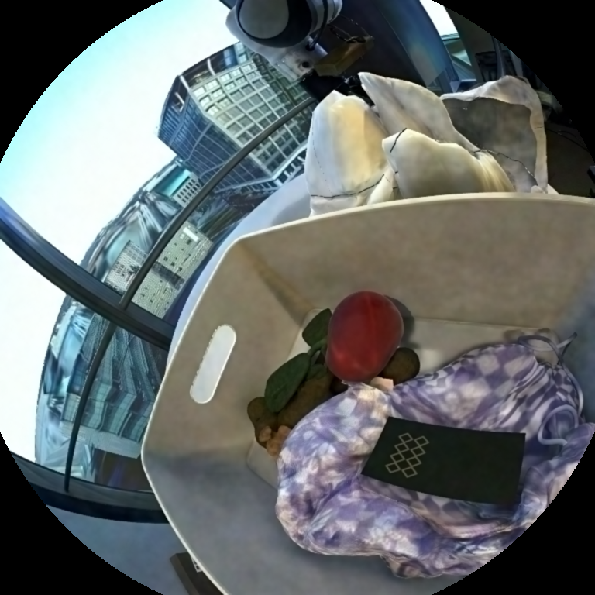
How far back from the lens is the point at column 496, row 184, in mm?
100 millimeters

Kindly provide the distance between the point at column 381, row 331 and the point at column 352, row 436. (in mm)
76 millimeters

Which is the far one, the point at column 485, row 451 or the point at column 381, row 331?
the point at column 381, row 331

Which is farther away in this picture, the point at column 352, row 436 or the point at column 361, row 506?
the point at column 352, row 436

